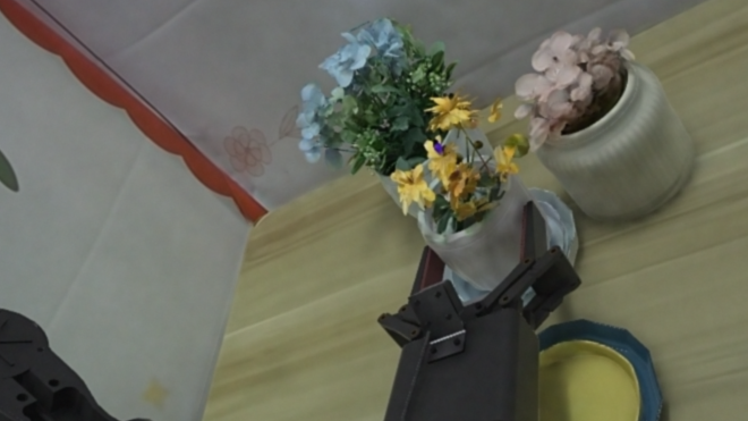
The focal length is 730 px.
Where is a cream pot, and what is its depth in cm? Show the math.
Position in the image: (596, 108)
Edge pixels: (544, 41), (656, 208)
Apparent size = sqrt((656 - 544)^2 + (208 - 41)^2) = 201 px
Actual size ≈ 15.4 cm
Distance = focal length * actual size / apparent size = 730 * 15.4 / 201 = 55.9 cm
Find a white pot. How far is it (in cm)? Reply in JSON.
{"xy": [475, 241], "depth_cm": 54.8}
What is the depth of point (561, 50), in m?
0.534
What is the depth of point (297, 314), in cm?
78.7
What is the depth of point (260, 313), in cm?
83.2
